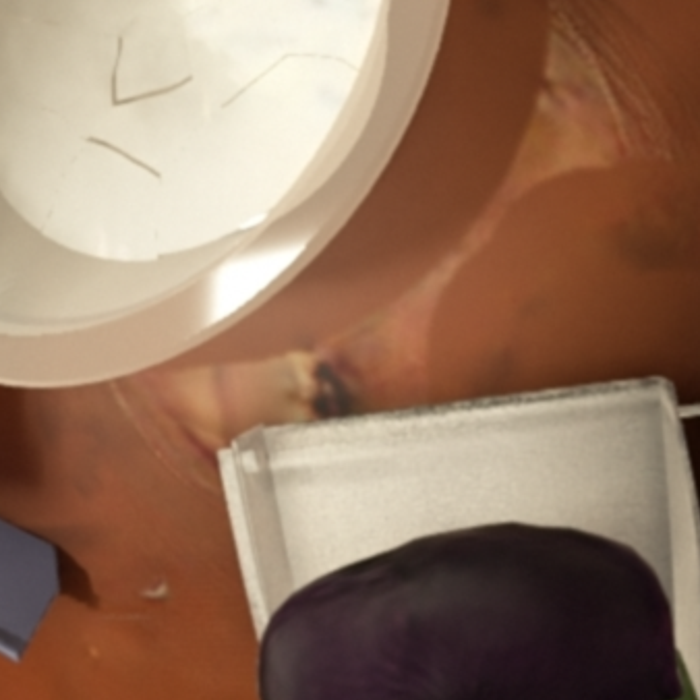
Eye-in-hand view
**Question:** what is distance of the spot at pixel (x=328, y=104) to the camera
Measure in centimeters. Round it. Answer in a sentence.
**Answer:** The spot at pixel (x=328, y=104) has a depth from the camera of 17cm.

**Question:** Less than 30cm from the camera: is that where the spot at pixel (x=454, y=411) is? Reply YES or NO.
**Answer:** YES

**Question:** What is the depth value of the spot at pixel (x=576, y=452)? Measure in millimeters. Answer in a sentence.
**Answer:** The z-distance from the camera to the spot at pixel (x=576, y=452) is 196mm.

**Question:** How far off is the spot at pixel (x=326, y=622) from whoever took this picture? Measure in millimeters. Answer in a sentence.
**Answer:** The z-distance from the camera to the spot at pixel (x=326, y=622) is 132mm.

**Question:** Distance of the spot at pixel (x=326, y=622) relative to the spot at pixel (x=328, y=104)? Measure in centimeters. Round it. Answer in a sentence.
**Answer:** Measured point to point, the spot at pixel (x=328, y=104) and the spot at pixel (x=326, y=622) are 11cm apart.

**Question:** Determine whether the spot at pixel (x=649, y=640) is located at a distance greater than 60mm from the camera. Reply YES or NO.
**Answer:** YES

